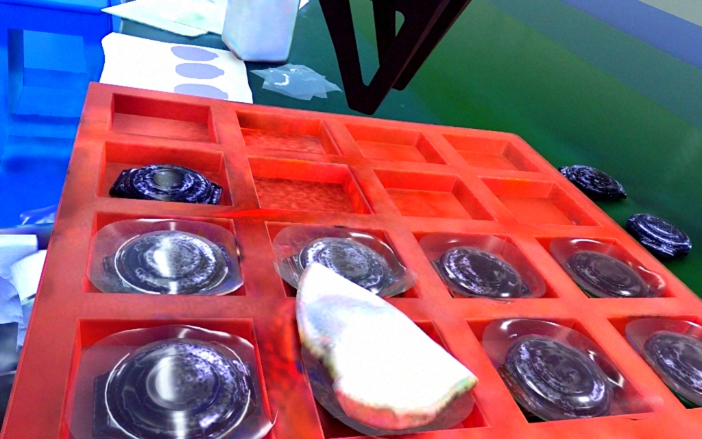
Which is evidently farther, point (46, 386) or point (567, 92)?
point (567, 92)

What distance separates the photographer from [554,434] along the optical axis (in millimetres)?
215

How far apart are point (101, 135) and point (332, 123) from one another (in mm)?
162

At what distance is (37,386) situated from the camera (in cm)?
18.3

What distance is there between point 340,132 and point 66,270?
22.7 cm

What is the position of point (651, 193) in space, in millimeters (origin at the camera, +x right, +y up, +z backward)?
(271, 23, -512)

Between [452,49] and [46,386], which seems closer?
[46,386]

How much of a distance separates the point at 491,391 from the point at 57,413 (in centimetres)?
15.6

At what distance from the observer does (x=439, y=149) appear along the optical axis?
0.426 m

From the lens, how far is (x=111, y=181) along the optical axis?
316mm

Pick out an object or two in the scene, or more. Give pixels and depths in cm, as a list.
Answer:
- white paper sheet [155,56]: 51.4 cm
- white cloth [422,385]: 21.3 cm
- dark round watch [658,236]: 41.6 cm

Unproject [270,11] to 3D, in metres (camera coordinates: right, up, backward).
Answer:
(-0.076, 0.197, -0.537)

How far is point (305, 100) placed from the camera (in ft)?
1.685

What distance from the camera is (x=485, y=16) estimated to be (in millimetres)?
1035

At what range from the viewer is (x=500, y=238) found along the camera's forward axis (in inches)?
13.30

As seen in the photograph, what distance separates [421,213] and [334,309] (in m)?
0.151

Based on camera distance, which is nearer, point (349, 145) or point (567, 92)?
point (349, 145)

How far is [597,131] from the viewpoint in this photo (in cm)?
62.6
